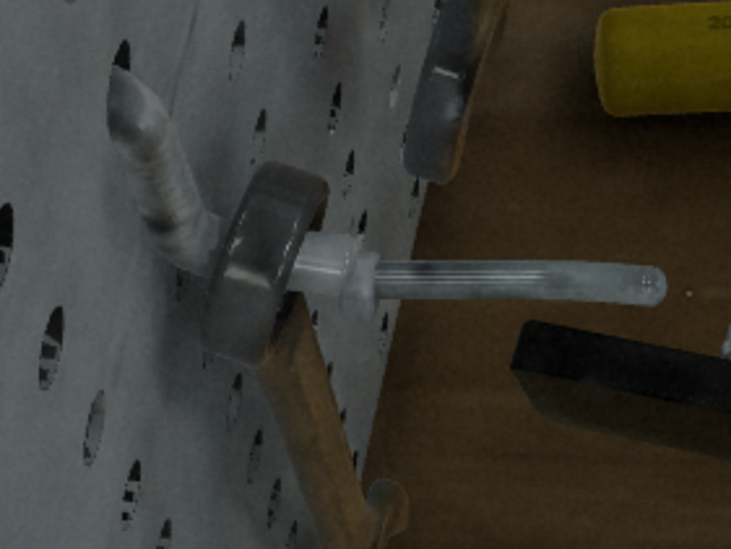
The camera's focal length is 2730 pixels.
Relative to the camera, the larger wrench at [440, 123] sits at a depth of 334 mm.
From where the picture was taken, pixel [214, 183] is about 300 mm away.
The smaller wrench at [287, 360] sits 308 mm from the camera.
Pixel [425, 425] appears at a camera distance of 485 mm.
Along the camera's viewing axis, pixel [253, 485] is 366 mm out.
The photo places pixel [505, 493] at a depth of 480 mm.
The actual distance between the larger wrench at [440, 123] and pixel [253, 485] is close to 62 mm.
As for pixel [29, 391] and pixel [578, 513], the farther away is pixel [578, 513].
